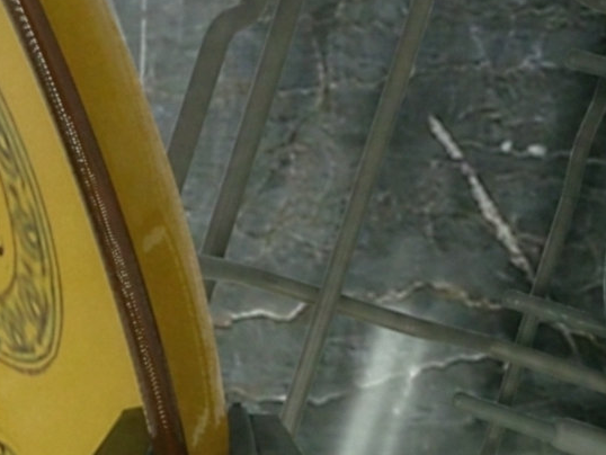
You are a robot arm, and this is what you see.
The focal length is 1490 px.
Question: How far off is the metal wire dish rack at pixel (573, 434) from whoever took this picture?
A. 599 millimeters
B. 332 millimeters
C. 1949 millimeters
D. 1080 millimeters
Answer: B

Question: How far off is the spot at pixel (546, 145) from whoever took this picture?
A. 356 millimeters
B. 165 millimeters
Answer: A

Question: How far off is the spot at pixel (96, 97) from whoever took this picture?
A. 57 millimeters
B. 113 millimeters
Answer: B

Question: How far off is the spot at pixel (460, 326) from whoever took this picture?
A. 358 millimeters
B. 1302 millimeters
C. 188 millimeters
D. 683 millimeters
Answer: A

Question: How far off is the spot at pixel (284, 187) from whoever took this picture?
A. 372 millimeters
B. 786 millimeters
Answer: A

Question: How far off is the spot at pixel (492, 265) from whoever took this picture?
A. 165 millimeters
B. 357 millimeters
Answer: B

